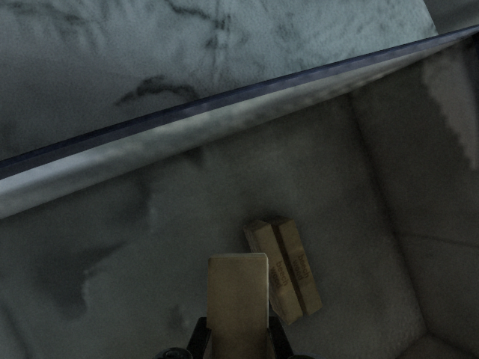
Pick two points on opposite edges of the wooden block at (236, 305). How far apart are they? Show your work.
True size ≈ 2.5 cm
Opposite edges: (207, 305), (268, 305)
Size in pixels = 268 − 207 = 61 px
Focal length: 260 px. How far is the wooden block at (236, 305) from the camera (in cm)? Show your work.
Depth = focal length × true size / size in pixels = 260 × 2.5 / 61 = 10.7 cm
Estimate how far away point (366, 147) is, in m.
0.25
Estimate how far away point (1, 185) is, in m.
0.09
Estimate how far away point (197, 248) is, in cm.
19.8
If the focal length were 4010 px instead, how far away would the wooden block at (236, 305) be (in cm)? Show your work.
Depth = focal length × true size / size in pixels = 4010 × 2.5 / 61 = 164.3 cm
